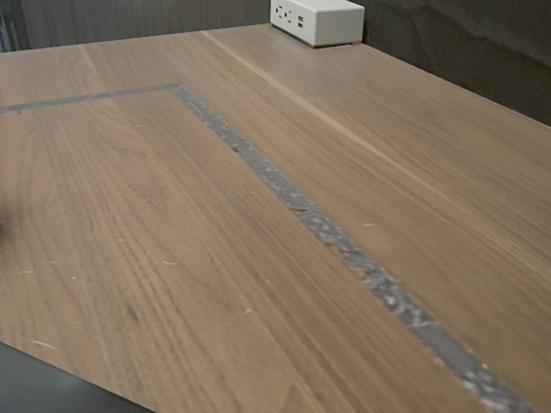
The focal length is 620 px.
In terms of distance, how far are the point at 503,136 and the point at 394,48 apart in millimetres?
260

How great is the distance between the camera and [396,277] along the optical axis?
0.360m

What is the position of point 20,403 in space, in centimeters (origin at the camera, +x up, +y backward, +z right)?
(-5.5, -17.1, -7.1)

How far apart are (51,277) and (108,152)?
0.176 meters

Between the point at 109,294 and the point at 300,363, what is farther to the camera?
the point at 109,294

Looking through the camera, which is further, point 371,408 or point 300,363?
point 300,363

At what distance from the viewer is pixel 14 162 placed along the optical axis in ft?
1.626

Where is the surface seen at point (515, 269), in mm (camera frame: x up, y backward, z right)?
(-37, -367, 141)

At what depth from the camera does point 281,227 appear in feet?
1.339

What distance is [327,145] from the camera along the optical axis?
1.720 ft

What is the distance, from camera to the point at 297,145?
20.65 inches

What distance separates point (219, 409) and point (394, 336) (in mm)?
98

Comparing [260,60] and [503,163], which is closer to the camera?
[503,163]

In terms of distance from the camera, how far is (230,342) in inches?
12.29

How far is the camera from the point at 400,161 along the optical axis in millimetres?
496

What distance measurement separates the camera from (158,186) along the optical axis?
46.0 centimetres

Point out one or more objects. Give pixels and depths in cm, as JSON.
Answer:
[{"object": "white power socket box", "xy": [307, 12], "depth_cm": 77.7}]

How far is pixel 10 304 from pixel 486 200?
0.317 m
